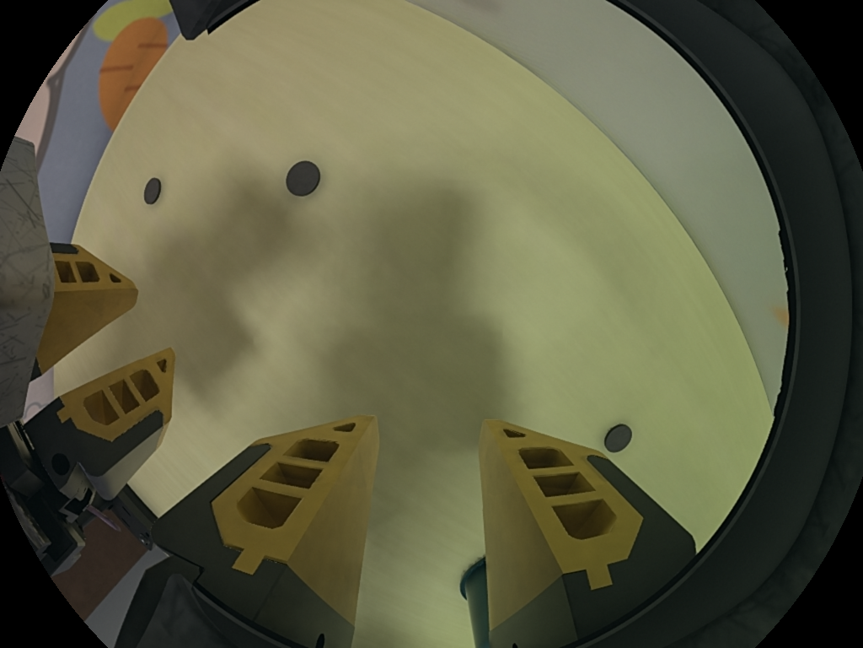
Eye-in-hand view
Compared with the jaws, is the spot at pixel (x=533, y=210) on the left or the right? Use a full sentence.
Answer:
Measured against the claw, the spot at pixel (x=533, y=210) lies right.
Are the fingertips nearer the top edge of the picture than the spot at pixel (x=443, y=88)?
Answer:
No.
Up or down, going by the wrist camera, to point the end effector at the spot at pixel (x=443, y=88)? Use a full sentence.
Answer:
For the fingers to point right at the spot at pixel (x=443, y=88), the wrist-cam view says move up.
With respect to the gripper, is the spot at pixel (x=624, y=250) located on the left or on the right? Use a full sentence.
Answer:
Horizontally, the spot at pixel (x=624, y=250) is offset from the gripper to the right.
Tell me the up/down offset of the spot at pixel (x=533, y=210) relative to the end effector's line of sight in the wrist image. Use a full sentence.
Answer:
Viewed through the wrist-mounted camera, the spot at pixel (x=533, y=210) is displaced vertically from the gripper's boresight by 5.8 centimetres up.
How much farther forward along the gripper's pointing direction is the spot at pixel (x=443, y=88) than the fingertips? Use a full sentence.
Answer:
The spot at pixel (x=443, y=88) lies ahead of the gripper tips, along the gripper axis, by 10.3 centimetres.
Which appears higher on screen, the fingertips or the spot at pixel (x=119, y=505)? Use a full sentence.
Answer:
The fingertips are higher in the photo.
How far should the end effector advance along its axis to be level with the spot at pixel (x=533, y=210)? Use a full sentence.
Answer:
In the gripper's forward direction, the gap from the tips to the spot at pixel (x=533, y=210) measures 8.3 centimetres.
